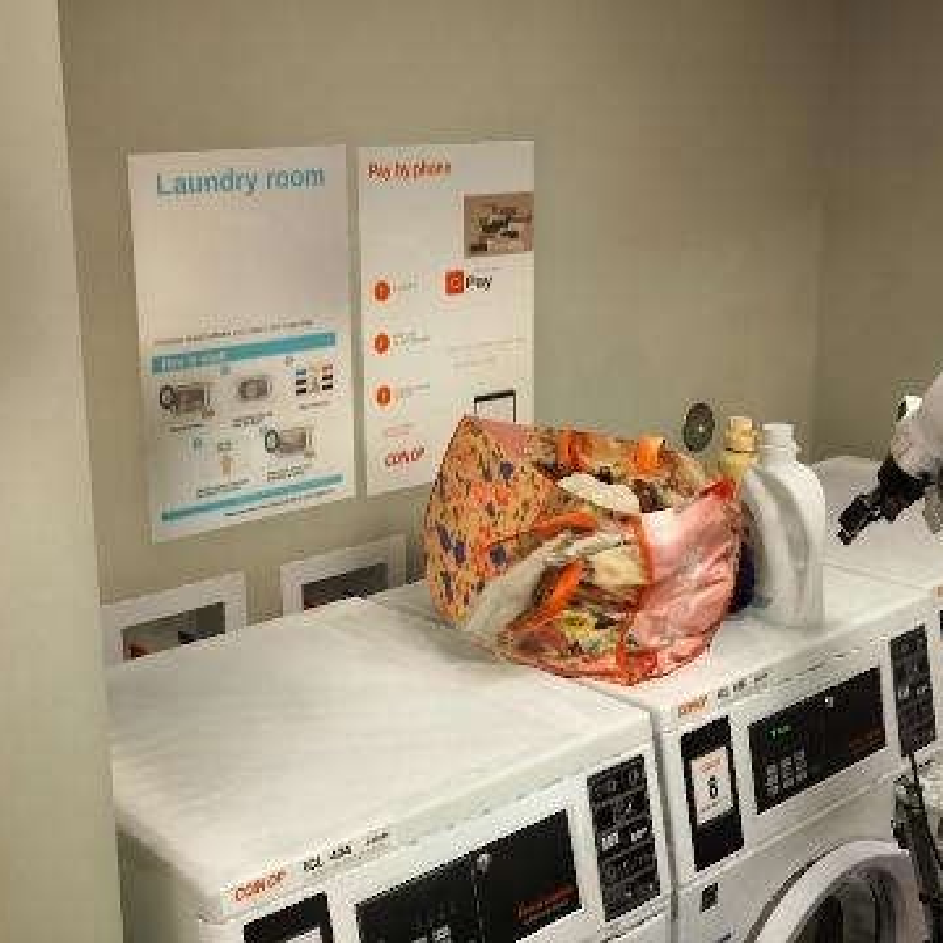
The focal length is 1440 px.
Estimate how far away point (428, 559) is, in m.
2.281
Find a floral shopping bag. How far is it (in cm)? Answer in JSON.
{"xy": [684, 538], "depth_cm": 198.9}
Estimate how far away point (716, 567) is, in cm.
207.1
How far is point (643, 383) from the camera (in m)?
2.993
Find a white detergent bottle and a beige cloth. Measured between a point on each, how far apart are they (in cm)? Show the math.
White detergent bottle: pixel (781, 546), depth ≈ 220.1 cm
Beige cloth: pixel (535, 572), depth ≈ 203.4 cm
Gap in the image plane ≈ 38.9 cm
Depth gap = 220.1 - 203.4 = 16.7 cm
Distance = √(gap in the image plane² + depth gap²) = √(38.9² + 16.7²) = 42.3 cm
